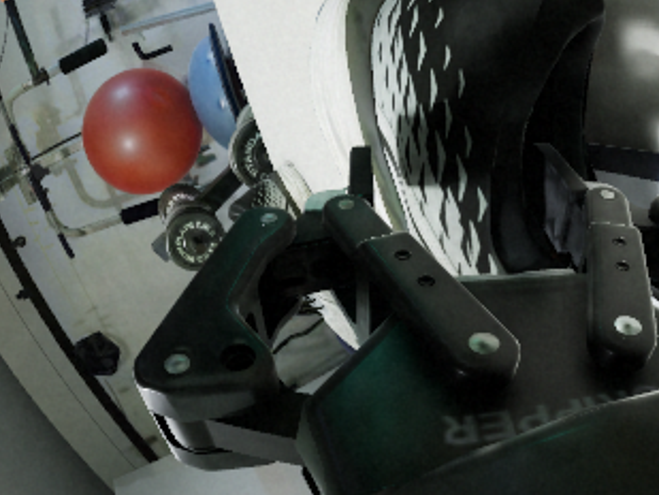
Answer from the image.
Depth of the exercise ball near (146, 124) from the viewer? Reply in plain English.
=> Measured from the camera, the exercise ball near (146, 124) is 183.9 cm away.
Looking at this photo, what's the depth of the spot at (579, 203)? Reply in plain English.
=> From where the picture was taken, the spot at (579, 203) is about 12.3 cm away.
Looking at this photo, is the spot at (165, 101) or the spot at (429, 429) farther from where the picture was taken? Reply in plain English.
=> Seen from the camera, of the spot at (165, 101) and the spot at (429, 429) the further one is the spot at (165, 101).
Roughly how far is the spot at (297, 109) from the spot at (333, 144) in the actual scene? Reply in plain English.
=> distance from the spot at (297, 109) to the spot at (333, 144) is roughly 35.8 cm
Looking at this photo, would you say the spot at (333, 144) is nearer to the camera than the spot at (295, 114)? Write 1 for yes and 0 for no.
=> 1
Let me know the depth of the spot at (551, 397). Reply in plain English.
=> From the viewpoint of this photo, the spot at (551, 397) is 7.0 cm away.
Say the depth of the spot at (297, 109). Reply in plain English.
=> Measured from the camera, the spot at (297, 109) is 53.1 cm away.
